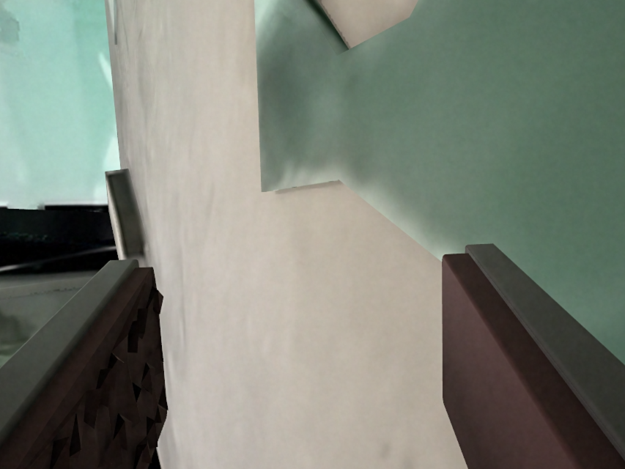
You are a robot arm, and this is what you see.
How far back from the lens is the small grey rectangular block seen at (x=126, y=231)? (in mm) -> 929 mm
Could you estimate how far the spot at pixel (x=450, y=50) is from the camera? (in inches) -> 6.7 in
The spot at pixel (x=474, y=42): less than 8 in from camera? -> yes
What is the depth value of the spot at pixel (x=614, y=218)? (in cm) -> 12.6 cm
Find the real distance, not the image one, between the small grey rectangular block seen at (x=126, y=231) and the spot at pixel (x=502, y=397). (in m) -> 0.894 m
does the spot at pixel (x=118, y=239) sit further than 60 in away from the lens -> no
